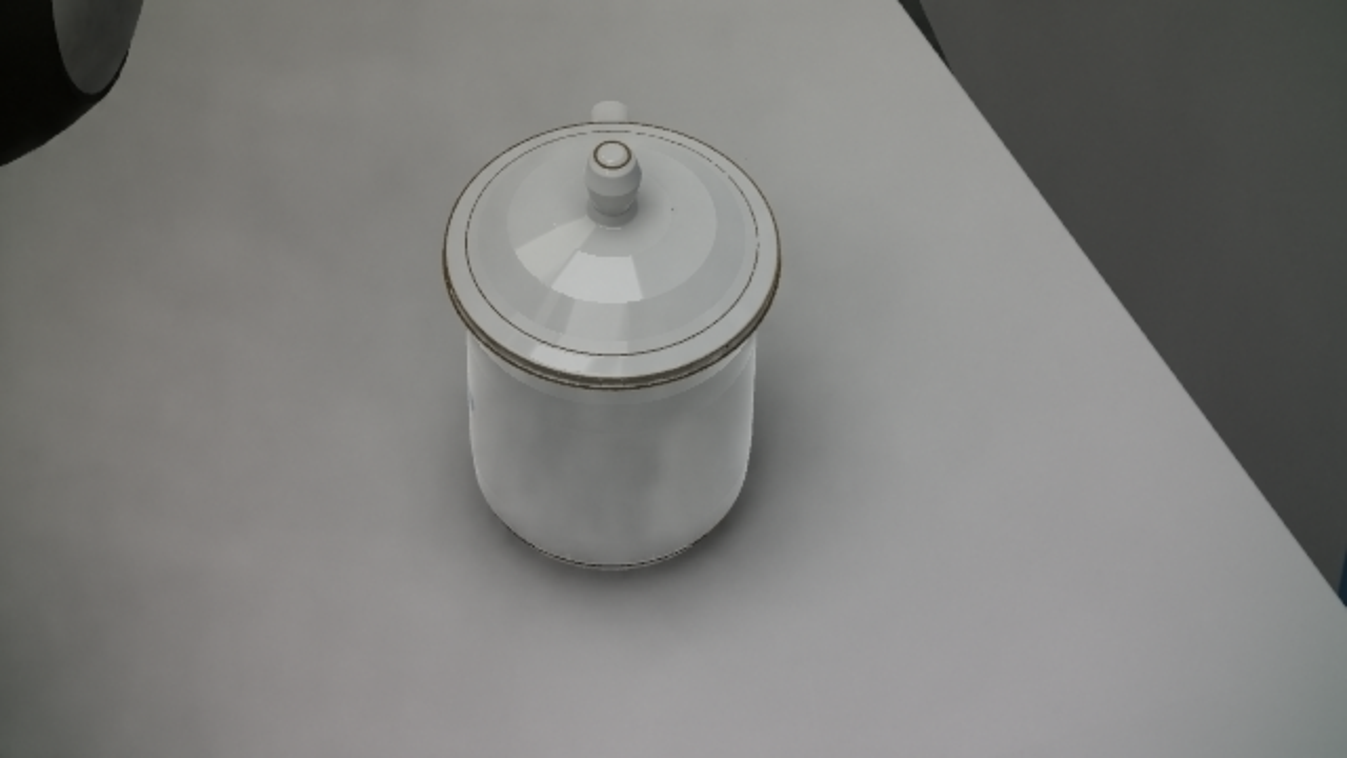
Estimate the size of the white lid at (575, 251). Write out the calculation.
Real size ≈ 9.0 cm
Opposite edges: (444, 251), (780, 251)
Apparent size = 780 − 444 = 336 px
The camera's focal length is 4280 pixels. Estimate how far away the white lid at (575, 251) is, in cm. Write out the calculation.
Depth = focal length × real size / apparent size = 4280 × 9.0 / 336 = 114.6 cm
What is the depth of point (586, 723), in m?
1.180
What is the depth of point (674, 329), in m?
1.131
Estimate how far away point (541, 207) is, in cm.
114.5
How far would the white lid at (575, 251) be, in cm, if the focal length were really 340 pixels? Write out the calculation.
Depth = focal length × real size / apparent size = 340 × 9.0 / 336 = 9.1 cm
